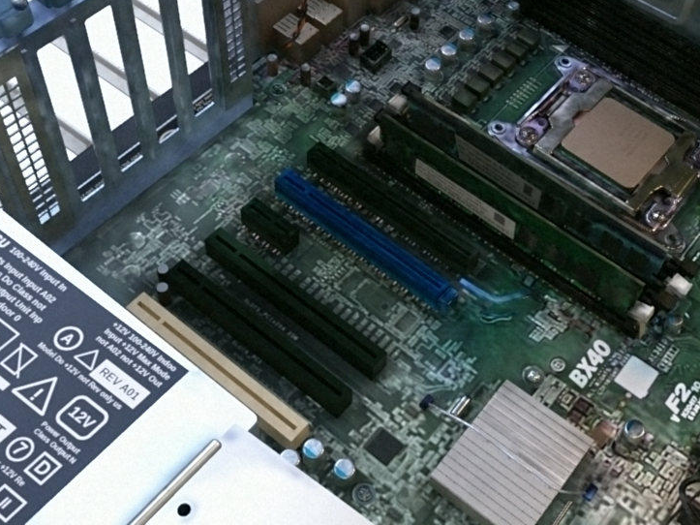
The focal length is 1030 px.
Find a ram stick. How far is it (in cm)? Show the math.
Location: (519, 228)
Endpoints: (379, 132), (635, 301)
Size in pixels = √((635 − 379)² + (301 − 132)²) = 307 px
Actual size ≈ 13.2 cm
Depth = focal length × actual size ÷ size in pixels = 1030 × 13.2 ÷ 307 = 44.3 cm
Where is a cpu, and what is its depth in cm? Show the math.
Location: (629, 152)
Endpoints: (572, 118), (661, 172)
Size in pixels = √((661 − 572)² + (172 − 118)²) = 104 px
Actual size ≈ 4.9 cm
Depth = focal length × actual size ÷ size in pixels = 1030 × 4.9 ÷ 104 = 48.5 cm
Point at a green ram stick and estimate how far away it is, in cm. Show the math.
Location: (547, 195)
Endpoints: (408, 106), (660, 267)
Size in pixels = √((660 − 408)² + (267 − 106)²) = 299 px
Actual size ≈ 13.1 cm
Depth = focal length × actual size ÷ size in pixels = 1030 × 13.1 ÷ 299 = 45.1 cm
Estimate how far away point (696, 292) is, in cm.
44.5
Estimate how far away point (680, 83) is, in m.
0.52
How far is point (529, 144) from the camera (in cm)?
47.9
